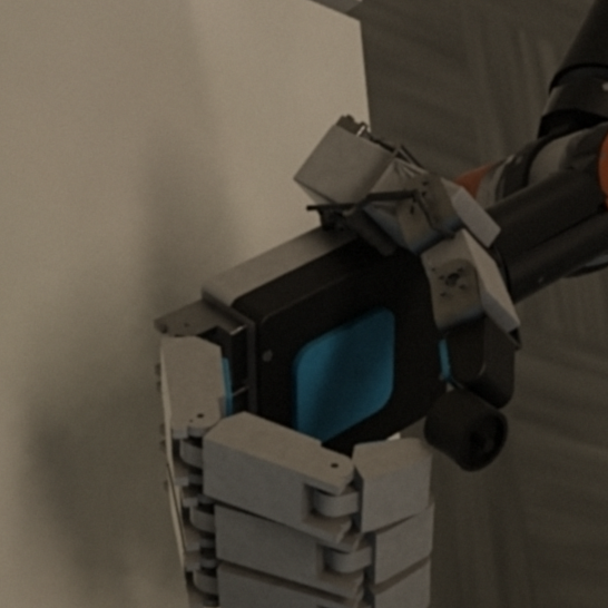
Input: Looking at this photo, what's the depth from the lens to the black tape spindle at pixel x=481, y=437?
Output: around 24.1 inches
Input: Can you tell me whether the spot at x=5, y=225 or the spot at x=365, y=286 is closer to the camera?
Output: the spot at x=365, y=286
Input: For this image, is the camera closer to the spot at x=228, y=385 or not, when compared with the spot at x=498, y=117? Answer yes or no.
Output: yes
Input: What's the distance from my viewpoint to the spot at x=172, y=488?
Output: around 27.5 inches
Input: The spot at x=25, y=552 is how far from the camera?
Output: around 30.1 inches
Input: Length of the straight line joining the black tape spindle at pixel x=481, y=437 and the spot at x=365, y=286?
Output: around 4.8 inches
